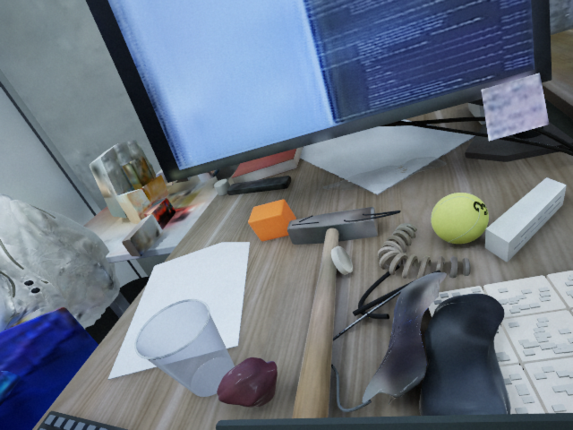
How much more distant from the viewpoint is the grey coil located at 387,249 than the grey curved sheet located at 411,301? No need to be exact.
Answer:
approx. 5 in
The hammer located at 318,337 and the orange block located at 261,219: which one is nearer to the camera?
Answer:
the hammer
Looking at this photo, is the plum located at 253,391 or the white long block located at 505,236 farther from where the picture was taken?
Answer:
the white long block
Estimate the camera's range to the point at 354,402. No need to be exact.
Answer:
approx. 14 in
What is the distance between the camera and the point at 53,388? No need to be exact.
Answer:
approx. 33 in
